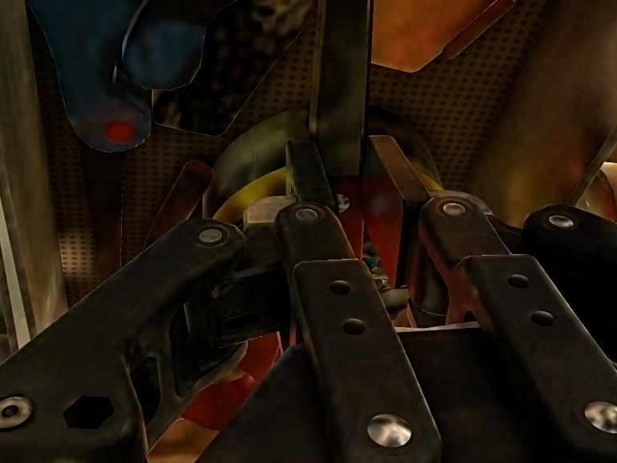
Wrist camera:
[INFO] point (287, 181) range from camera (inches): 7
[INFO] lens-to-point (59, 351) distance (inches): 4
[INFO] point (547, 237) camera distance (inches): 5
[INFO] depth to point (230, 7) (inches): 7
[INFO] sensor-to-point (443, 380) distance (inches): 4
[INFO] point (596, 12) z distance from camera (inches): 7
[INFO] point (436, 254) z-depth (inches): 5
